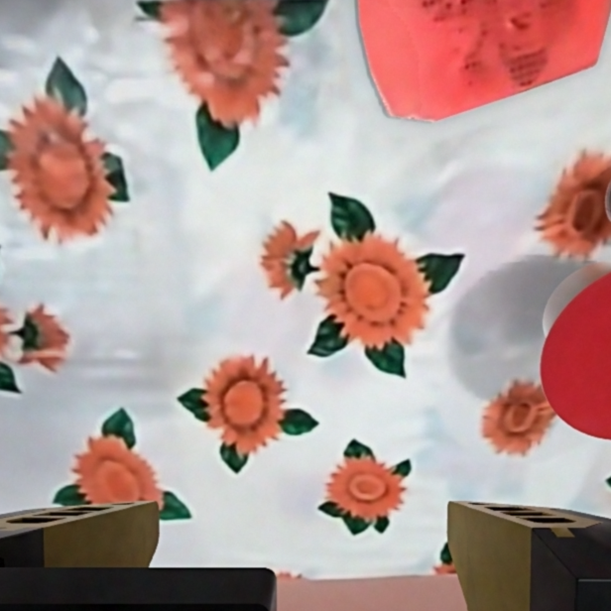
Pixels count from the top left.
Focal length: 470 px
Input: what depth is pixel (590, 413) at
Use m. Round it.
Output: Around 0.32 metres.
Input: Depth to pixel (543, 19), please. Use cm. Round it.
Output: Depth: 29 centimetres.
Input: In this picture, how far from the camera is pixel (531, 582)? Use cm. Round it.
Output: The depth is 9 centimetres.
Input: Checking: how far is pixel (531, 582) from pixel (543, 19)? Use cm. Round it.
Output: That's roughly 33 centimetres.
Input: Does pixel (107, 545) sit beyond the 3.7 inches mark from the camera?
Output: Yes.
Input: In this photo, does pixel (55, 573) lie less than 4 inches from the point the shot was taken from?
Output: Yes.
